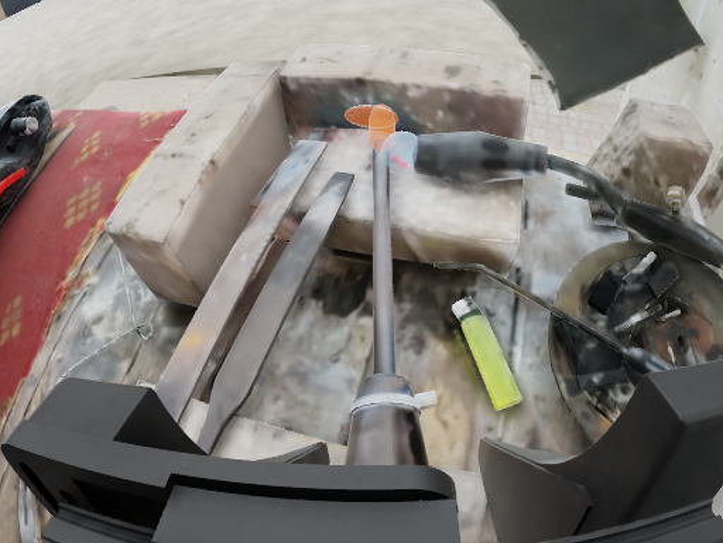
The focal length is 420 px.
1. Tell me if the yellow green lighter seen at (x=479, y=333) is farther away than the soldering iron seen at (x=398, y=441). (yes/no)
yes
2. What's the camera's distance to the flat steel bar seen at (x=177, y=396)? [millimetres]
It's roughly 206 mm from the lens.
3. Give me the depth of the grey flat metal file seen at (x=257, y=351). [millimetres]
218 mm from the camera.
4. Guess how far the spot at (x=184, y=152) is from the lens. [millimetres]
It's roughly 269 mm from the lens.
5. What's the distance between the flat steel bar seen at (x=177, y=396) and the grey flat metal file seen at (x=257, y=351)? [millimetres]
Just about 53 mm.
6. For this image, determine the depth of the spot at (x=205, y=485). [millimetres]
Close to 38 mm.
